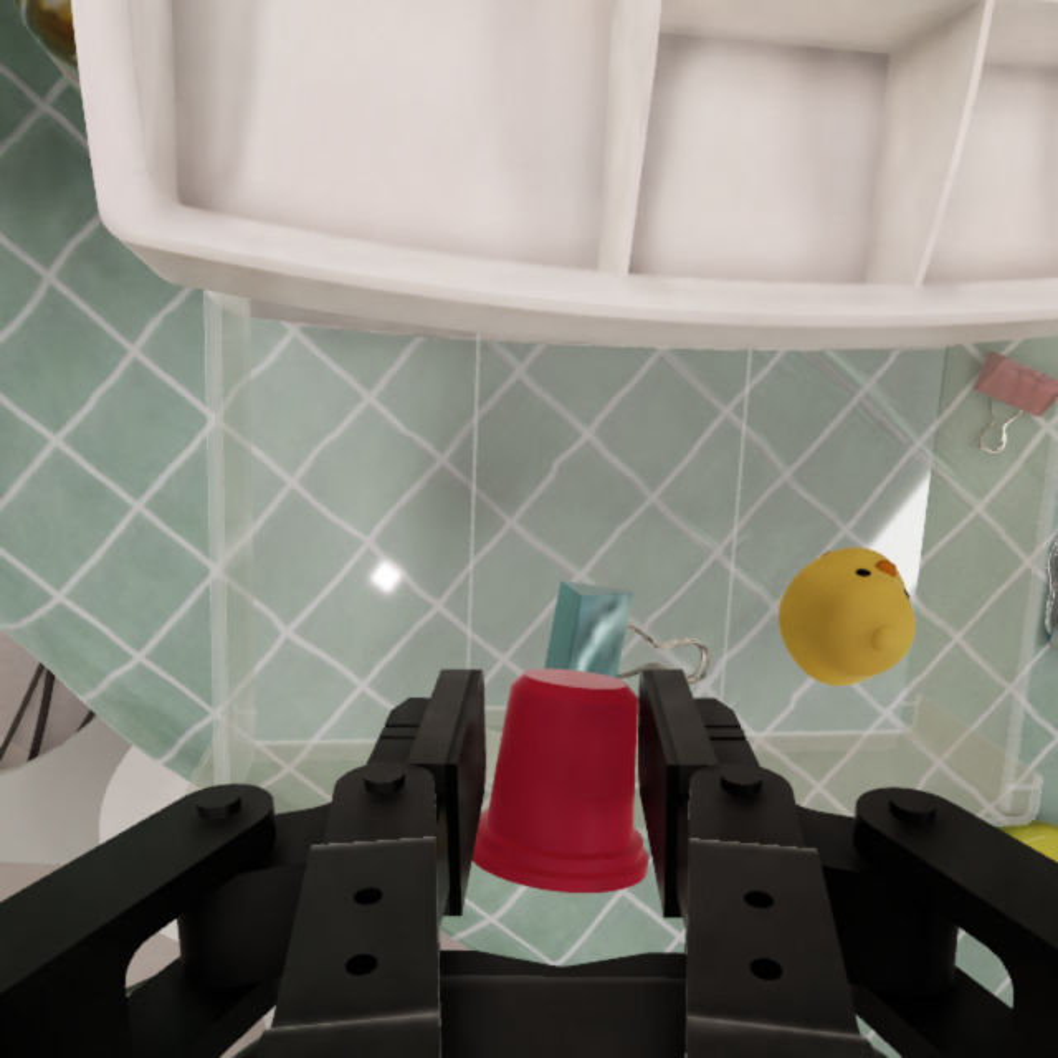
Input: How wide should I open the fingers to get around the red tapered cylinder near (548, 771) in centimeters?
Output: Roughly 2.3 centimetres
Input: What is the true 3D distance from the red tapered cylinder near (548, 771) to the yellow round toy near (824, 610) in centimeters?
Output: Roughly 13.0 centimetres
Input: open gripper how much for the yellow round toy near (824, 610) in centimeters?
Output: Roughly 3.6 centimetres
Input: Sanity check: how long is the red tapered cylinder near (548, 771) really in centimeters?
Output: Roughly 3.5 centimetres
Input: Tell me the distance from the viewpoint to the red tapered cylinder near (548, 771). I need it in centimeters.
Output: Roughly 14.7 centimetres
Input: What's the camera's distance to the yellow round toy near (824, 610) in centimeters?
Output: Roughly 25.1 centimetres
